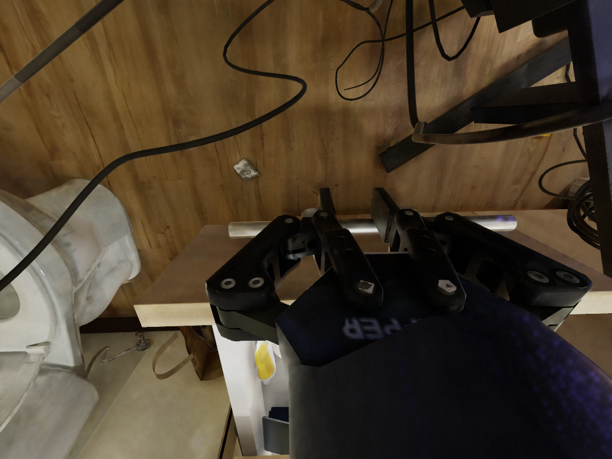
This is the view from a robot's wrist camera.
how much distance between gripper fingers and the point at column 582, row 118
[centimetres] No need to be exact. ~18 cm
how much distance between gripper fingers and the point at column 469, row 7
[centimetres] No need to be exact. ~25 cm
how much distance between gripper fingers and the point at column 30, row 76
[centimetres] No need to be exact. ~20 cm
